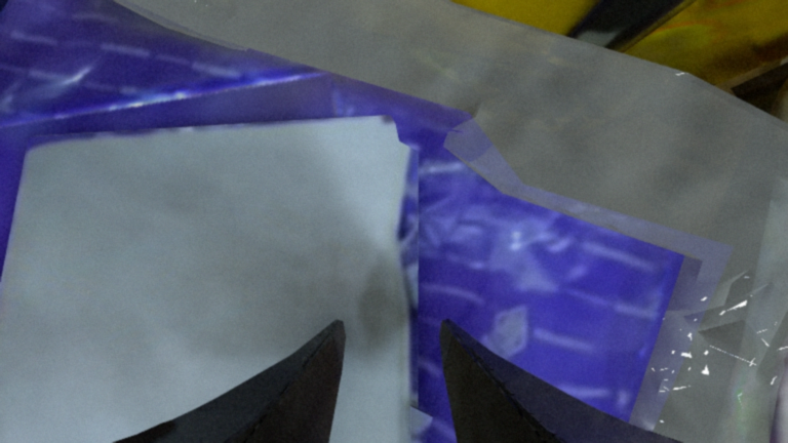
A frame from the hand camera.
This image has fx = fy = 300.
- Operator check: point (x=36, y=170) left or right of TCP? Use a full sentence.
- The lateral correction needed for point (x=36, y=170) is to the left.
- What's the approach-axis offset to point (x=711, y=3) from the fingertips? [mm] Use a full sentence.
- To be level with point (x=711, y=3), the gripper must still advance 143 millimetres.
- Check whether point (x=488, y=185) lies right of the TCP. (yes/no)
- yes
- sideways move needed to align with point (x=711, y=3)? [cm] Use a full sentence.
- Measured left/right from the fingertips, point (x=711, y=3) sits 18.2 centimetres right.
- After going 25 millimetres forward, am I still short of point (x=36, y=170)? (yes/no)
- yes
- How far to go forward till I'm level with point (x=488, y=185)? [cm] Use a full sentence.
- Counting only the direction the gripper points, point (x=488, y=185) is ahead of the jaw tips by 5.5 centimetres.
